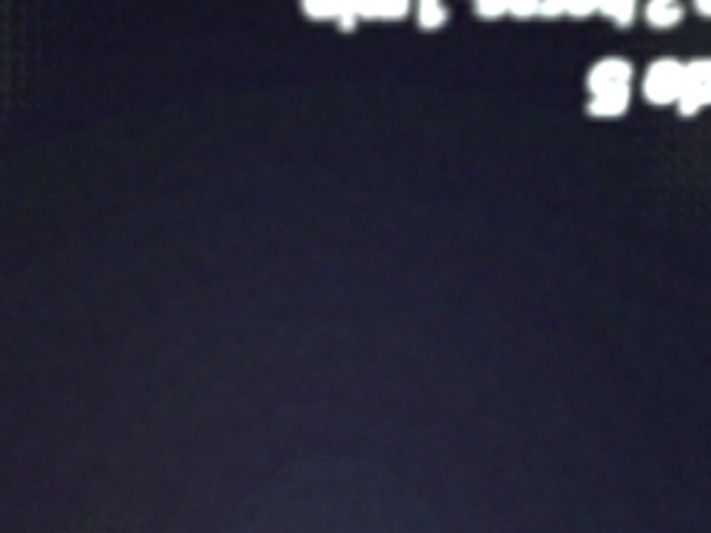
**Kindly provide the distance between the spot at pixel (392, 172) and the spot at pixel (34, 29). (in centimetres)**
2.0 centimeters

**Depth estimate for the spot at pixel (190, 265), please.
A. 8.8 centimeters
B. 2.9 centimeters
C. 5.0 centimeters**
A

**Tell me the distance from the camera to the spot at pixel (365, 335).
A. 19.8 centimeters
B. 9.1 centimeters
C. 4.1 centimeters**
B

**What distance is the spot at pixel (311, 150) from the camera at?
A. 5.4 centimeters
B. 8.4 centimeters**
B

**distance from camera to the spot at pixel (216, 384)?
A. 9.2 centimeters
B. 4.1 centimeters
C. 6.1 centimeters
D. 2.7 centimeters**
A

**How far into the scene is the spot at pixel (34, 29), counting from the camera?
A. 22.2 centimeters
B. 4.8 centimeters
C. 13.3 centimeters
D. 8.0 centimeters**
D

